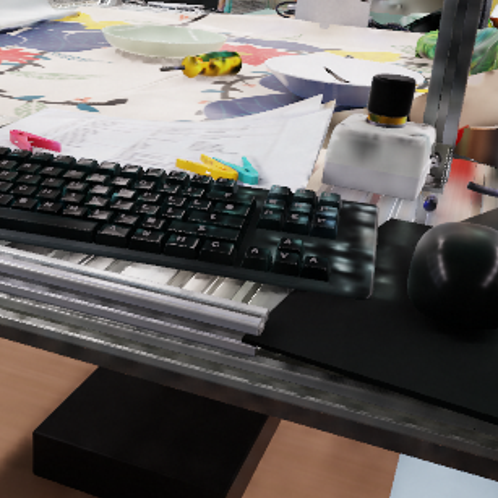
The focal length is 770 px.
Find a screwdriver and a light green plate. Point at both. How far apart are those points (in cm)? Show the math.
Screwdriver: at (198, 64), depth ≈ 101.1 cm
Light green plate: at (154, 47), depth ≈ 112.4 cm
Offset in the image plane ≈ 8.0 cm
Depth offset = 112.4 - 101.1 = 11.3 cm
Total distance = √(offset in the image plane² + depth offset²) = √(8.0² + 11.3²) = 13.8 cm
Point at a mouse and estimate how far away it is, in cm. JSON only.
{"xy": [471, 279], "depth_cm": 38.9}
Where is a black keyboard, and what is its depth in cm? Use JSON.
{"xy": [219, 226], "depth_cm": 48.8}
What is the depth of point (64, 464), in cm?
132.6
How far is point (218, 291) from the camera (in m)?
0.440
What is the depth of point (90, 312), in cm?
41.5
